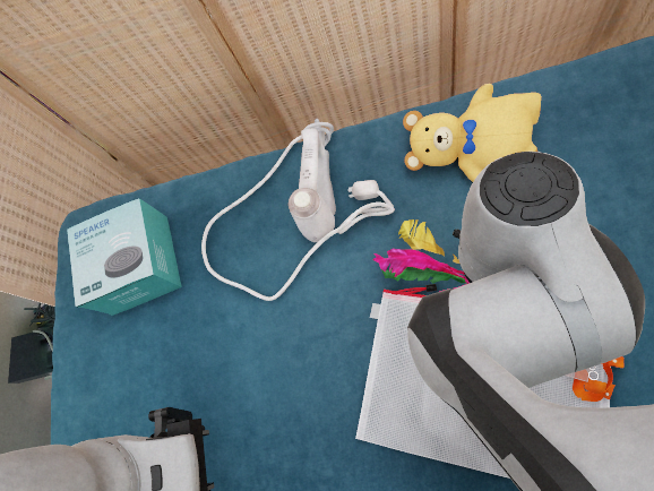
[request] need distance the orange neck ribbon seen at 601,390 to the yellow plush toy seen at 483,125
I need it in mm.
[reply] 435
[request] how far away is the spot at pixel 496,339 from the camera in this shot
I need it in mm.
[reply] 334
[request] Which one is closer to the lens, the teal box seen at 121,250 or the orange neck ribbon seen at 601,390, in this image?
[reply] orange neck ribbon
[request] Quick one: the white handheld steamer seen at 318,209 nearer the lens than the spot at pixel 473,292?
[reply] no
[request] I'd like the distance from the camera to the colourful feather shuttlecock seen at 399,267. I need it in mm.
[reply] 720
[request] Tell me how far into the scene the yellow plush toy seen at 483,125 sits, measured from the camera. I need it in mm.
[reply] 722
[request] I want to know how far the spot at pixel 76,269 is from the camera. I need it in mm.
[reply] 820
